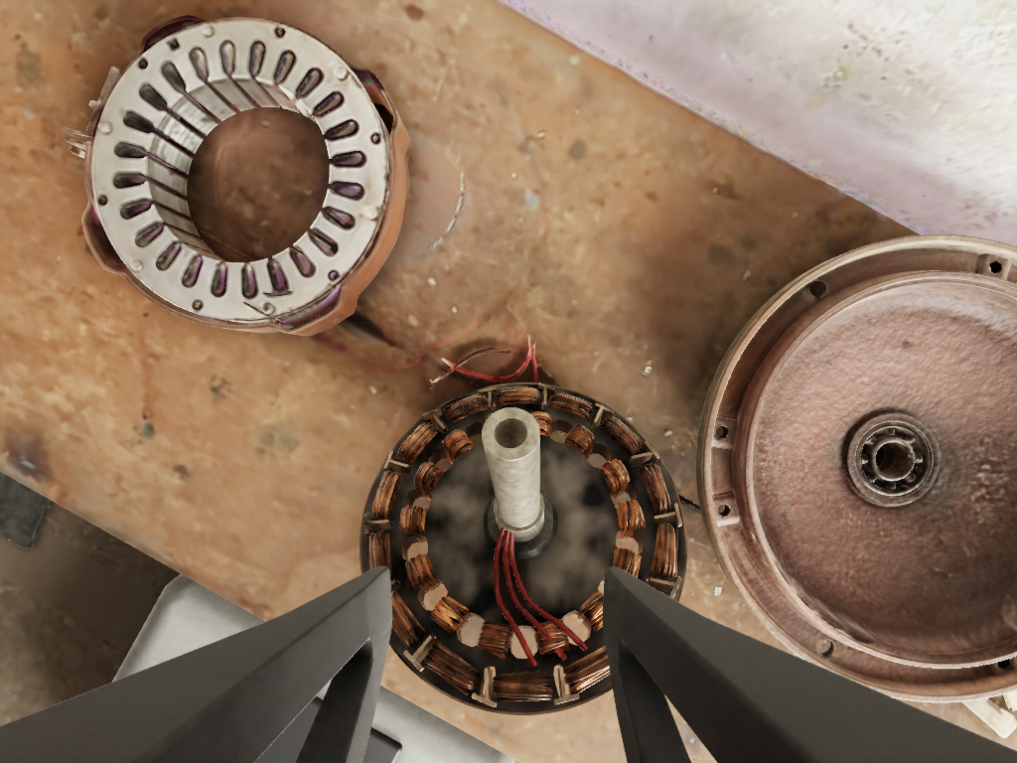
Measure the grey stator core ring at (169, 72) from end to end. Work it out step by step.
Real size ~ 15.0 cm
Endpoints: (103, 88), (384, 262)
Size in the image = sqrt((384 - 103)**2 + (262 - 88)**2) = 331 px
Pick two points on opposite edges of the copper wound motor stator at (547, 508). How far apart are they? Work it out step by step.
Real size ~ 13.4 cm
Endpoints: (419, 676), (620, 414)
Size in the image = sqrt((620 - 419)**2 + (676 - 414)**2) = 330 px
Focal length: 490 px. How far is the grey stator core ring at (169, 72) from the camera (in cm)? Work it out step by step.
Depth = focal length * real size / size in the image = 490 * 15.0 / 331 = 22.2 cm
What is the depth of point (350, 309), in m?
0.244
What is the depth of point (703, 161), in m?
0.255
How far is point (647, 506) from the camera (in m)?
0.211
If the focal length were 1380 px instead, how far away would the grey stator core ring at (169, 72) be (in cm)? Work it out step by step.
Depth = focal length * real size / size in the image = 1380 * 15.0 / 331 = 62.5 cm
